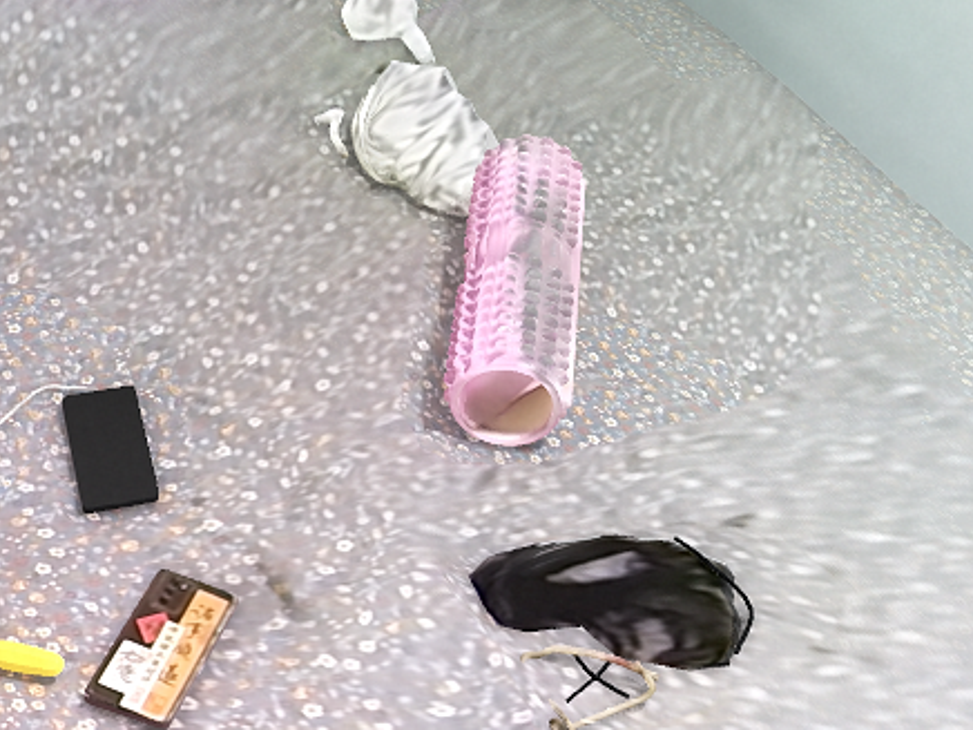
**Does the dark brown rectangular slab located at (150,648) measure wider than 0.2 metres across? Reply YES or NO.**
NO

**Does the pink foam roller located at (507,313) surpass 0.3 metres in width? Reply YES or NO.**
NO

